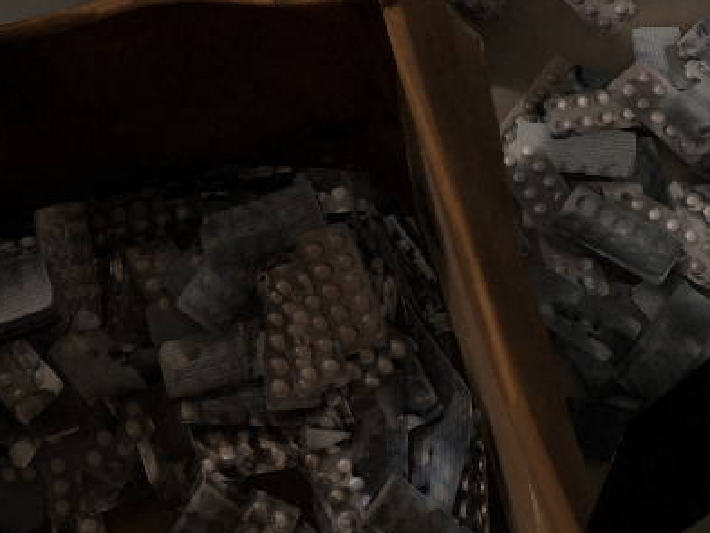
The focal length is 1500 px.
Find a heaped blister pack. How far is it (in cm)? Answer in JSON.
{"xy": [644, 259], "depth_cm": 98.5}
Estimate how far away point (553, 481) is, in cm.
66.3
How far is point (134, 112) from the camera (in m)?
0.886
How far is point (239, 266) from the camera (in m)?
0.931
